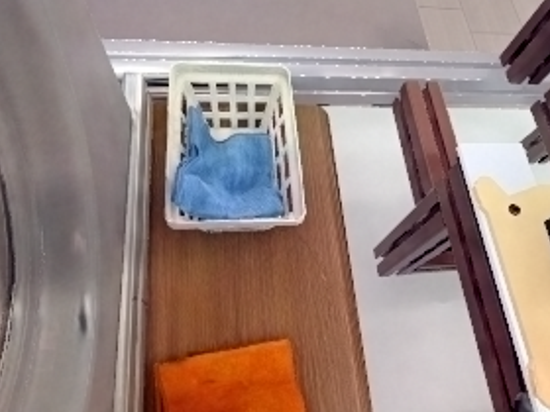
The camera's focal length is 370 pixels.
How far away from the viewer does the blue cloth at (x=240, y=163) sit? Answer: 341 millimeters
How far off is the basket at (x=207, y=71) from whoever took this picture? Answer: 332 millimeters
distance from camera to the washing machine at (x=54, y=87)? Answer: 202 millimeters
